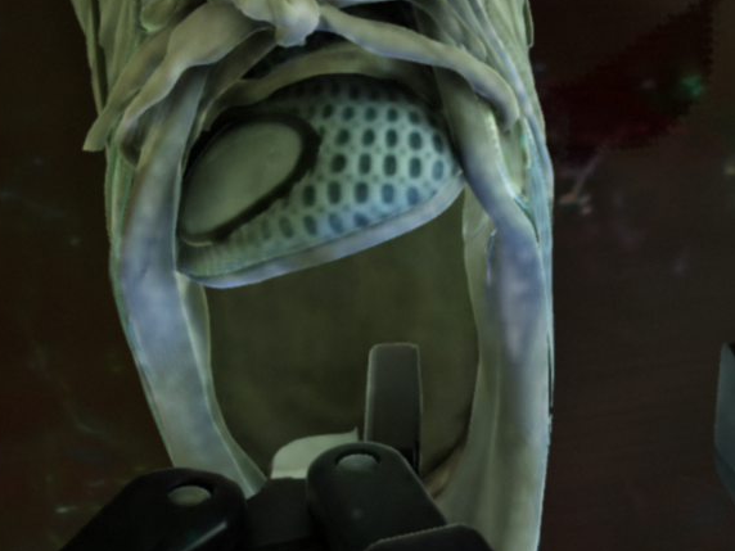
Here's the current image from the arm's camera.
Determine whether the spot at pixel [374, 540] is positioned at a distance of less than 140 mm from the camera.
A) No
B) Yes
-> B
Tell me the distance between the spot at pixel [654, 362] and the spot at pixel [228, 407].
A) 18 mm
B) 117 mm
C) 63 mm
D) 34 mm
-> B
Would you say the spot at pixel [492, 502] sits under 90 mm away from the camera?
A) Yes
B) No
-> B
